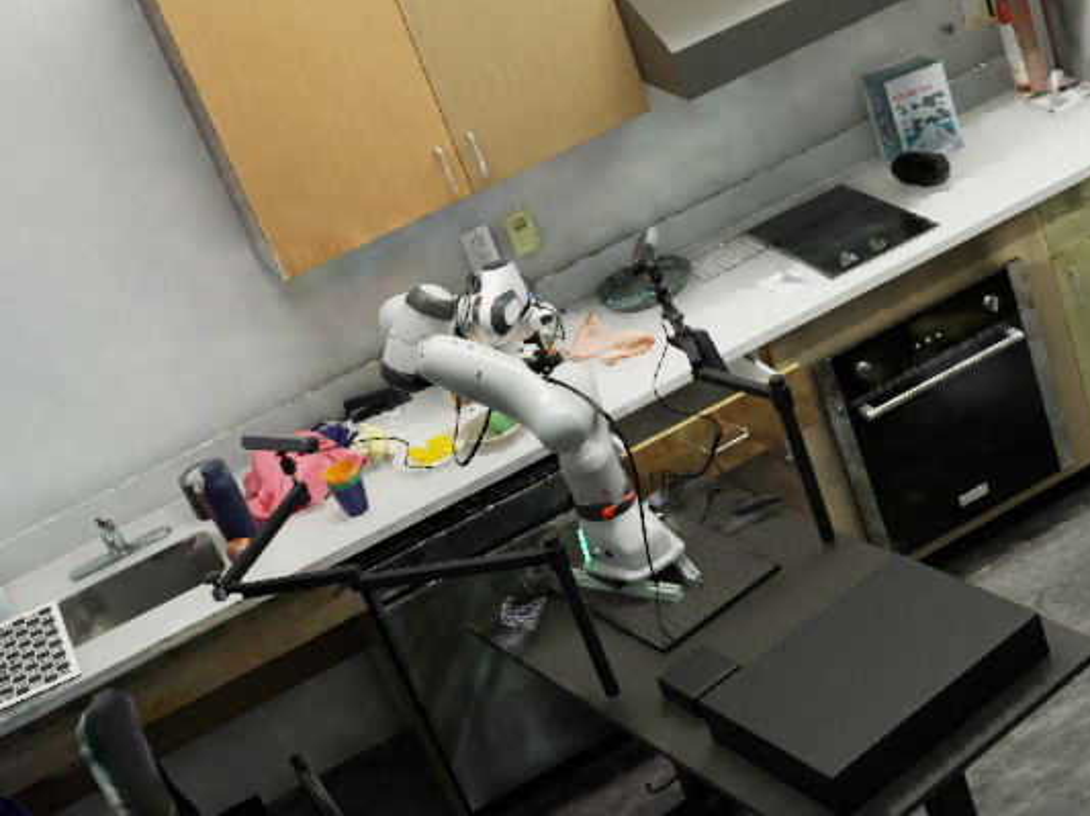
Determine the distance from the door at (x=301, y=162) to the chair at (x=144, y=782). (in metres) 1.33 m
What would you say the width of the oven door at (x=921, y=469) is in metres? 0.59 m
